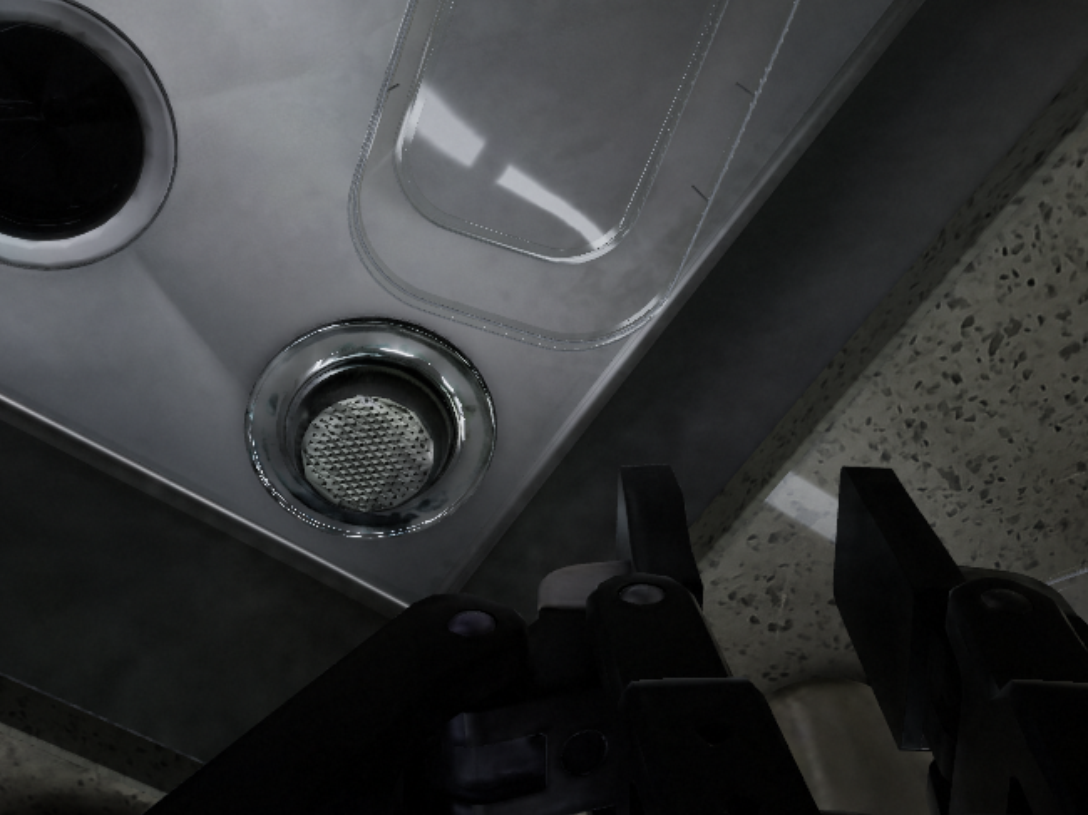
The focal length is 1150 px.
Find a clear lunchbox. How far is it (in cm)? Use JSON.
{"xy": [591, 0], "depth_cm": 45.0}
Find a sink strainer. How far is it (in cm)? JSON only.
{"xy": [382, 440], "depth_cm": 49.8}
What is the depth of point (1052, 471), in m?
0.370
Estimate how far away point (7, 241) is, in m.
0.482
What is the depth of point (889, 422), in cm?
35.9
